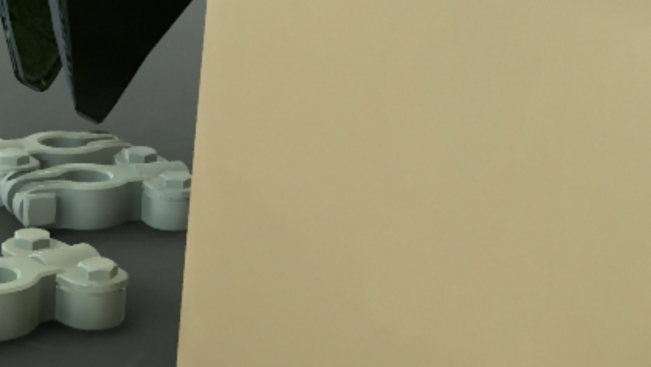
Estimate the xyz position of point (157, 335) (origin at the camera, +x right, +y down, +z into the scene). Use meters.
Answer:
(-0.047, 0.042, 0.475)

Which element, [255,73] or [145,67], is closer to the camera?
[255,73]

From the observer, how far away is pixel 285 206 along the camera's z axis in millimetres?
354

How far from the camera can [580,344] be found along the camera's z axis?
290 mm

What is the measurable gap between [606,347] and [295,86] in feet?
0.30

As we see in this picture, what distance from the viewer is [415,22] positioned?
1.035 feet

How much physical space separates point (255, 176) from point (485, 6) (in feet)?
0.26

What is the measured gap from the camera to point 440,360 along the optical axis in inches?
12.54

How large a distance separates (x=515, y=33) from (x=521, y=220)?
32 mm

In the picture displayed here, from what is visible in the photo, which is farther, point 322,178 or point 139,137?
point 139,137

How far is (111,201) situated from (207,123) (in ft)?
0.63

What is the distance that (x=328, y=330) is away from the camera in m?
0.35

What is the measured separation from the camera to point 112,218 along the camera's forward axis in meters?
0.56

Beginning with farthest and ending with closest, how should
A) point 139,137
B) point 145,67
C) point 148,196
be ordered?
point 145,67 → point 139,137 → point 148,196

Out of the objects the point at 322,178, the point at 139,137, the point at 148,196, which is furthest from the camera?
the point at 139,137

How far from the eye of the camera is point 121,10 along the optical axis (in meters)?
0.57

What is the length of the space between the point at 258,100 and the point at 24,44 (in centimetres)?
27.1

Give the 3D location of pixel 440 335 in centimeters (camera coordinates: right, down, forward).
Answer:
(2.1, 2.8, 31.8)

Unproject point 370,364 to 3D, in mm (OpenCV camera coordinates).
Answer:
(9, 36, 336)

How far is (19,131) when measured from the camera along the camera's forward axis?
67.2 cm

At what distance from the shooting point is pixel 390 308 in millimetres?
329

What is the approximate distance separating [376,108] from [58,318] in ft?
0.59

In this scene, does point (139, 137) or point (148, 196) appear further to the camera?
point (139, 137)
